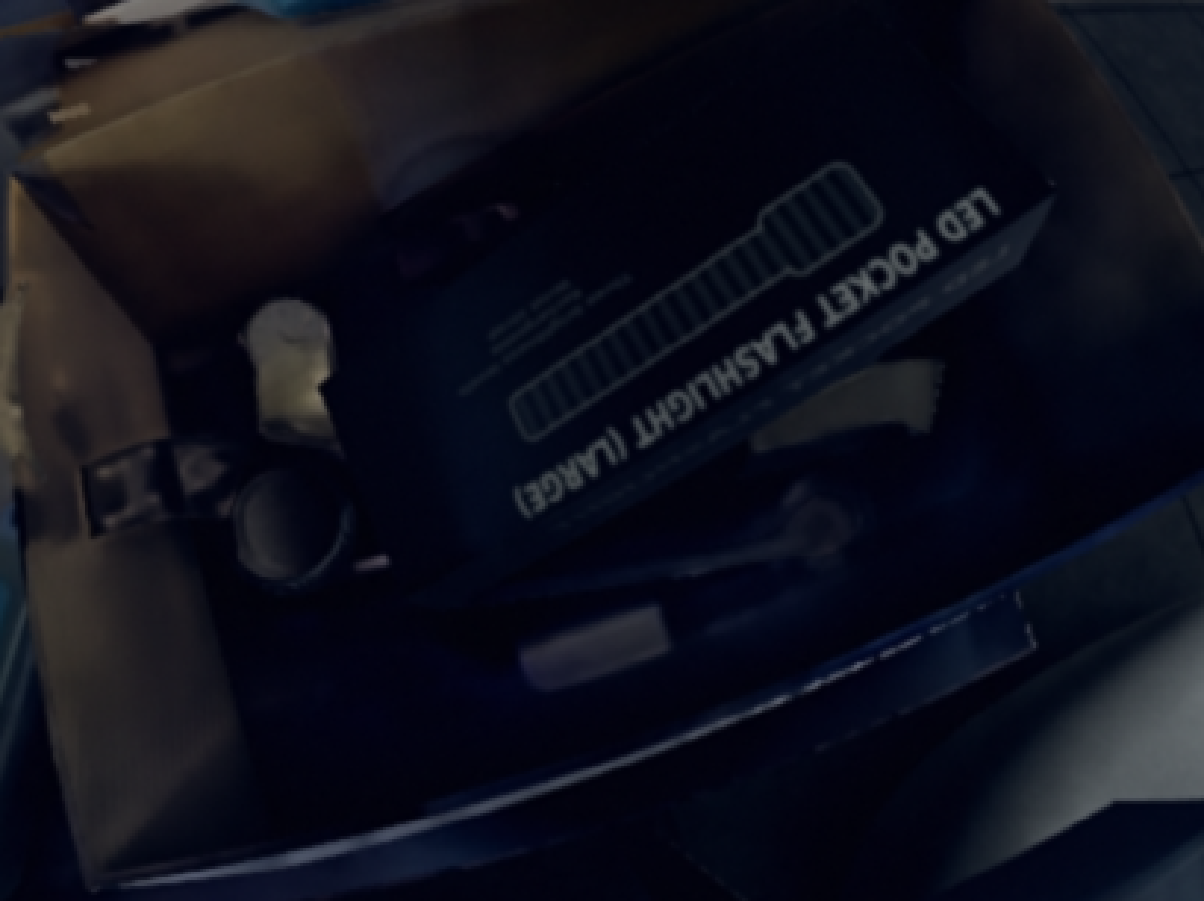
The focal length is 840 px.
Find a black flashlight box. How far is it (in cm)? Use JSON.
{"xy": [790, 189], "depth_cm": 19.8}
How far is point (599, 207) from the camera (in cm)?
22.6
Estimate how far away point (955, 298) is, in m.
0.197
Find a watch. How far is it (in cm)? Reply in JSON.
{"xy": [266, 540], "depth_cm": 27.6}
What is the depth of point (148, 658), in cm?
21.3
